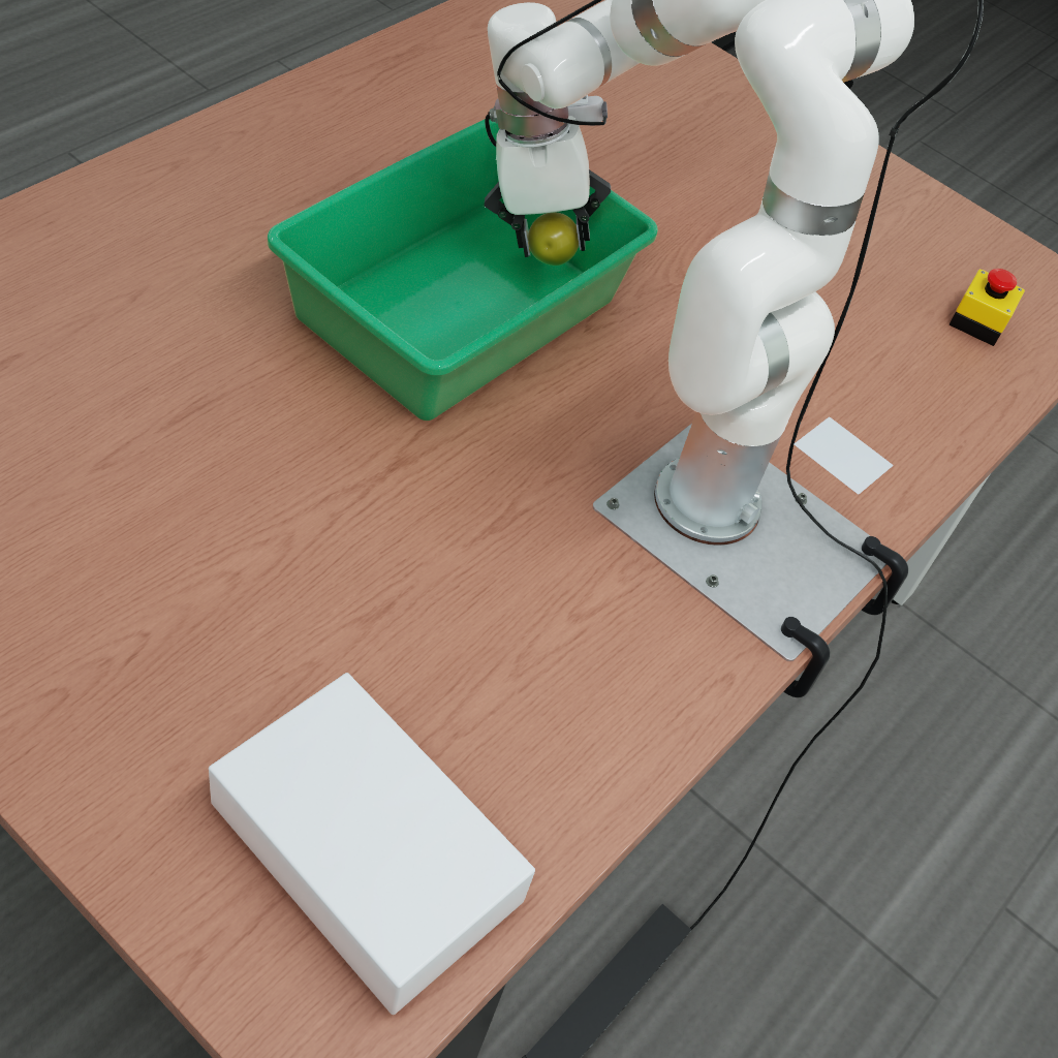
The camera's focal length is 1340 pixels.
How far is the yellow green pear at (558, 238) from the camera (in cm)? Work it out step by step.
Physical size ≈ 6.1 cm
Endpoints: (528, 238), (577, 238)
Apparent size = 577 − 528 = 49 px
Depth = focal length × physical size / apparent size = 1340 × 6.1 / 49 = 166.8 cm
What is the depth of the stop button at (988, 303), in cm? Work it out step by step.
Physical size ≈ 9.6 cm
Endpoints: (972, 335), (1006, 270)
Apparent size = √((1006 − 972)² + (335 − 270)²) = 73 px
Depth = focal length × physical size / apparent size = 1340 × 9.6 / 73 = 176.2 cm
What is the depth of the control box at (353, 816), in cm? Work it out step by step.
Physical size ≈ 26.9 cm
Endpoints: (272, 723), (469, 949)
Apparent size = √((469 − 272)² + (949 − 723)²) = 300 px
Depth = focal length × physical size / apparent size = 1340 × 26.9 / 300 = 120.2 cm
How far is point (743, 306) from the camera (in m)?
1.216
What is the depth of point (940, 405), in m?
1.739
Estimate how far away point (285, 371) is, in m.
1.602
